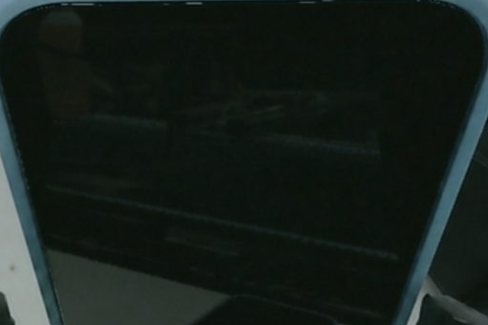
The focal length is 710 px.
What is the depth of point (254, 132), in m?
0.109
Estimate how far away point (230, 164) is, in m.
0.114
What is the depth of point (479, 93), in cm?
10.1
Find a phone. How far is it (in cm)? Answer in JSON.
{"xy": [167, 110], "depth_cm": 10.7}
